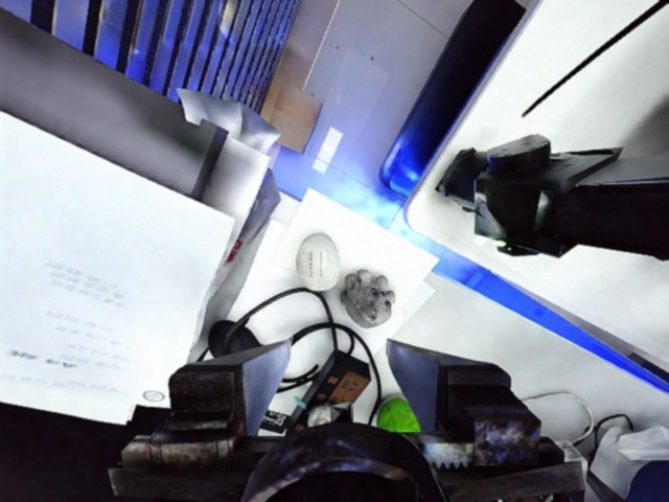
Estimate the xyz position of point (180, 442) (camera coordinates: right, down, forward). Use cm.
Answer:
(-5.8, 7.2, 8.2)

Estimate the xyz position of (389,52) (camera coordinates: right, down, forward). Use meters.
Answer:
(0.208, -0.752, 0.833)

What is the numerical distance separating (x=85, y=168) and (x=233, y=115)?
0.389 ft

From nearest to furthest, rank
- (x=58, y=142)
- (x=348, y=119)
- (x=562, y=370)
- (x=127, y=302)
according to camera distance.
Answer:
(x=58, y=142) → (x=127, y=302) → (x=562, y=370) → (x=348, y=119)

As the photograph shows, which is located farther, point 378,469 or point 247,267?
point 247,267

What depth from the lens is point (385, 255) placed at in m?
0.315

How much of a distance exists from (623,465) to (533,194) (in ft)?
2.331

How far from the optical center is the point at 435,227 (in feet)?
1.005

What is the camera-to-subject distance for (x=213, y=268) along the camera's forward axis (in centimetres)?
19.8

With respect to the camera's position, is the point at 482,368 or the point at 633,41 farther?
the point at 633,41

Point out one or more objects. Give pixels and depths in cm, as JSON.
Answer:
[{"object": "grey plush octopus", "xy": [365, 298], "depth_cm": 27.9}]

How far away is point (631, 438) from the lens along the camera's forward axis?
425 mm

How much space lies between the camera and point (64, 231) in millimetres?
182

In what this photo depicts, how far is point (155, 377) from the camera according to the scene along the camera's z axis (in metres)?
0.237

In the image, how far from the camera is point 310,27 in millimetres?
805

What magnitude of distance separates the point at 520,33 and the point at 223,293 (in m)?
0.479

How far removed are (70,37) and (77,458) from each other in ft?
1.743

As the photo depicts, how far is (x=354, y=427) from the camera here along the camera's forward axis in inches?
2.50
